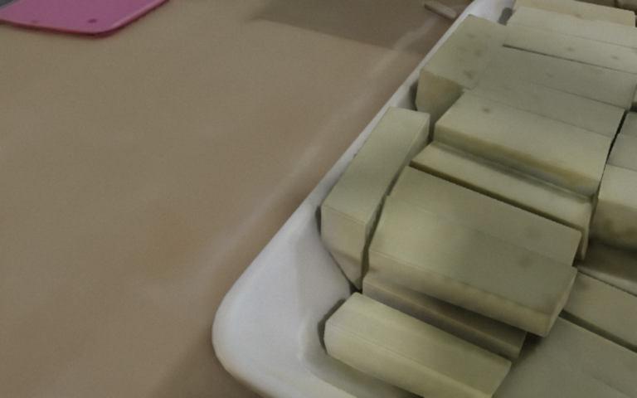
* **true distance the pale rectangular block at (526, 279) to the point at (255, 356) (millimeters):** 74
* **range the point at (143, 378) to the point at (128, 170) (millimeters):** 103
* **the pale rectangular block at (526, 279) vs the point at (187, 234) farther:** point at (187, 234)
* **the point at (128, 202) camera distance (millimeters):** 232
